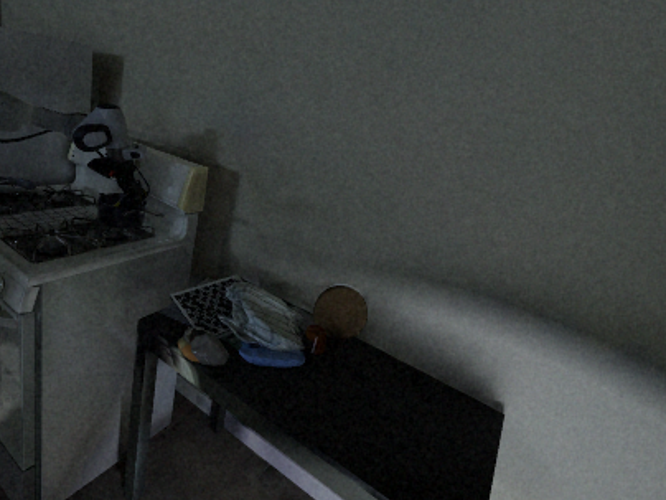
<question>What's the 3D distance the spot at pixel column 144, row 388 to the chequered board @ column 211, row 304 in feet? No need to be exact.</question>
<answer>1</answer>
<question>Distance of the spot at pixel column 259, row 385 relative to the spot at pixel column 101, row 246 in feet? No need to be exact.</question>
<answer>2</answer>
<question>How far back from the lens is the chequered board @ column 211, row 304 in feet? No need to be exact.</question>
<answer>4</answer>
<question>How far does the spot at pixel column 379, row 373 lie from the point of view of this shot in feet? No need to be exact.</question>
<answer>4</answer>
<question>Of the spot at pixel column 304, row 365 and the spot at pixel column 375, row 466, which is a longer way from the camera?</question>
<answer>spot at pixel column 304, row 365</answer>
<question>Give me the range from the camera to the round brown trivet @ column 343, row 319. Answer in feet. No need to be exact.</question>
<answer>5</answer>
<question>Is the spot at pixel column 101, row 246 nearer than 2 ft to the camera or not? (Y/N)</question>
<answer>N</answer>
